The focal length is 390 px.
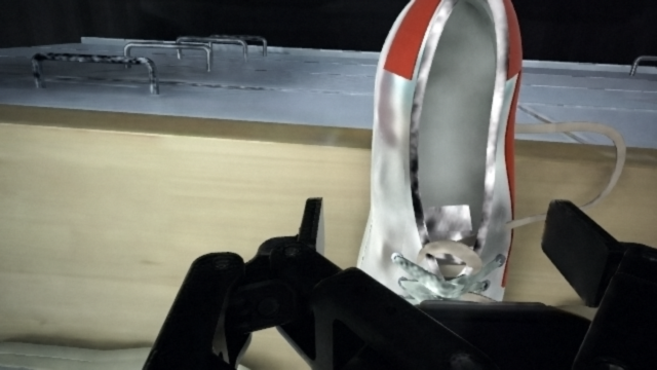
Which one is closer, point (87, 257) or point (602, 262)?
point (602, 262)

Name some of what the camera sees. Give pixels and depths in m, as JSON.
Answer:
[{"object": "white shoe", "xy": [470, 284], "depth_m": 0.164}, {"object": "drawer", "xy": [287, 65], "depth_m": 0.624}]

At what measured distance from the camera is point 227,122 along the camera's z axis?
0.831ft

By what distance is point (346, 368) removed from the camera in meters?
0.078

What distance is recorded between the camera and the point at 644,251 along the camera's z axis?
0.108 metres

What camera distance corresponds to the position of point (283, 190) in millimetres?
235

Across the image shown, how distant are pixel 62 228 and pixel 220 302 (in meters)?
0.223

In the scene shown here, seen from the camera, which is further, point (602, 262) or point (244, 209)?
point (244, 209)

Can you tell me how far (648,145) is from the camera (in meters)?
0.270

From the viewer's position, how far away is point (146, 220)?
0.251m

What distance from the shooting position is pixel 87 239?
26.1cm

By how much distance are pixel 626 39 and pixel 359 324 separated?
119.3cm

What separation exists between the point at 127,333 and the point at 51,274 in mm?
66

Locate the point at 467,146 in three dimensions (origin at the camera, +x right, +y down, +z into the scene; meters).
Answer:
(0.069, -0.019, 0.196)

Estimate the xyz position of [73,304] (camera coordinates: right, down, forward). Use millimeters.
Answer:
(-183, 86, 283)

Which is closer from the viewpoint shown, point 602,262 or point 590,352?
point 590,352

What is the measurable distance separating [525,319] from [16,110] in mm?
309

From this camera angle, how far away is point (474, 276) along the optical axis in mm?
164
